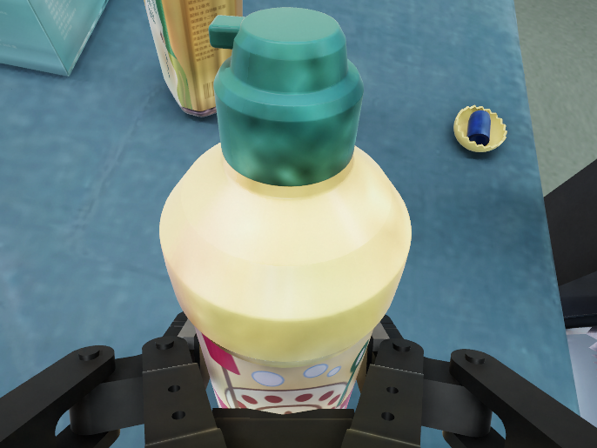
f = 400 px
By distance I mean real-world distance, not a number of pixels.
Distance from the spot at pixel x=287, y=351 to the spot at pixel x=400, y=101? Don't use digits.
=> thirty-five centimetres
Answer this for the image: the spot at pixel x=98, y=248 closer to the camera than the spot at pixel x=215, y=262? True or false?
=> false
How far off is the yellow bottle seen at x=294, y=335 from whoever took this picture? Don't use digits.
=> eight centimetres
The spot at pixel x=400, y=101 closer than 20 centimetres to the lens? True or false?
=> false
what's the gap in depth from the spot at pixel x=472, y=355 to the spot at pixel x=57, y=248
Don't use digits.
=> eighteen centimetres
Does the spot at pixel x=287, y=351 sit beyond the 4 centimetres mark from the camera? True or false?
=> true
